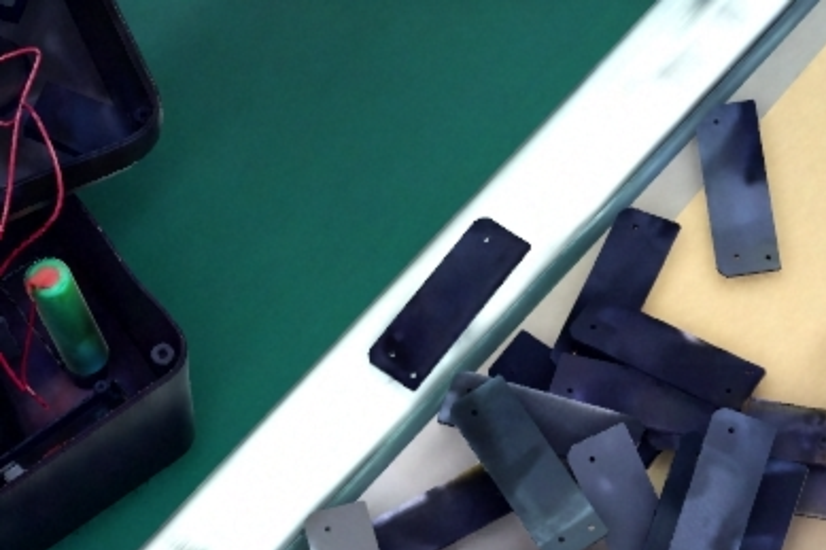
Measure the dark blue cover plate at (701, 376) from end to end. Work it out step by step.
True size: about 8.5 cm
Edges: (579, 313), (751, 393)
Size in pixels = sqrt((751 - 579)^2 + (393 - 313)^2) = 190 px
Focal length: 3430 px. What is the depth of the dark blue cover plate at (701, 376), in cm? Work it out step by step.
Distance from the camera = focal length * true size / size in pixels = 3430 * 8.5 / 190 = 153.4 cm
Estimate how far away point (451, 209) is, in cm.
152.8
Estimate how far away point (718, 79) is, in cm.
151.1
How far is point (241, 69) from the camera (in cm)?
155.8
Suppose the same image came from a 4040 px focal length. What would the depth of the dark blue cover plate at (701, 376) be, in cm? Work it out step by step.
Distance from the camera = focal length * true size / size in pixels = 4040 * 8.5 / 190 = 180.7 cm
